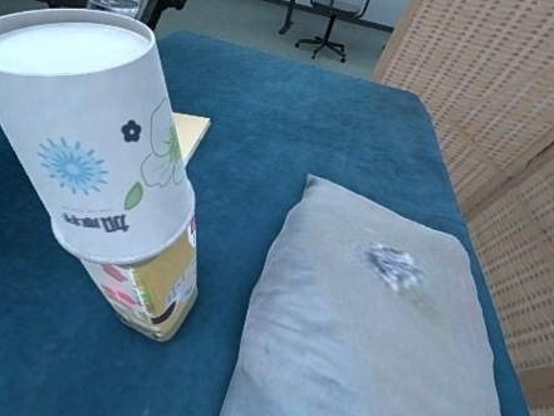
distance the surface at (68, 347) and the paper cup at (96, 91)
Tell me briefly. About 22.1cm, straight-line.
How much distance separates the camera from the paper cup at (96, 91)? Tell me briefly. I'd say 6.5cm.
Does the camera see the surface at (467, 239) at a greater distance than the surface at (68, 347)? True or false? True
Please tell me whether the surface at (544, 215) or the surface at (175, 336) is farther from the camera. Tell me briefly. That's the surface at (544, 215).
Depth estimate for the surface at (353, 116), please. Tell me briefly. Somewhere near 57.7cm.
